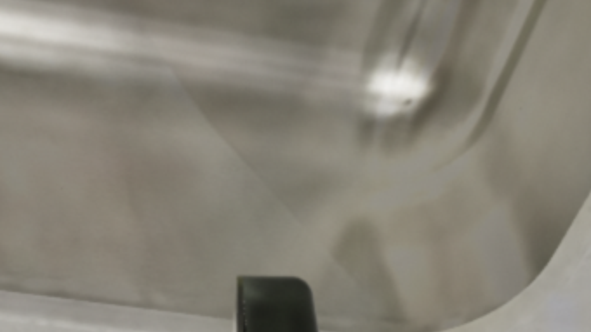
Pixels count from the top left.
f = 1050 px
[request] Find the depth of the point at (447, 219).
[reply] 15.2 in
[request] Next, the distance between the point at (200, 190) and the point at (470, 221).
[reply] 3.8 in
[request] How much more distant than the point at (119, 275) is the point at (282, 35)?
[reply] 3.4 in
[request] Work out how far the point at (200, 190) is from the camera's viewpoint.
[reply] 15.1 in
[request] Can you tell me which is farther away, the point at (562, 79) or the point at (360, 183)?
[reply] the point at (360, 183)
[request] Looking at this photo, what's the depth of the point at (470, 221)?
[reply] 14.9 in
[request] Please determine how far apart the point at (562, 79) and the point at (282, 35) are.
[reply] 4.8 in
